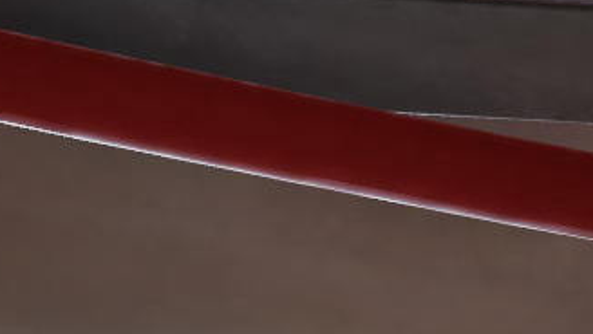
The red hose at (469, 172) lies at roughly 8 inches from the camera.
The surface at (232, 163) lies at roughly 8 inches from the camera.
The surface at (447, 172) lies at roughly 8 inches from the camera.
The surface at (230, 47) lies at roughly 9 inches from the camera.
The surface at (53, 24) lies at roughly 9 inches from the camera.
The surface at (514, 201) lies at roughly 8 inches from the camera.
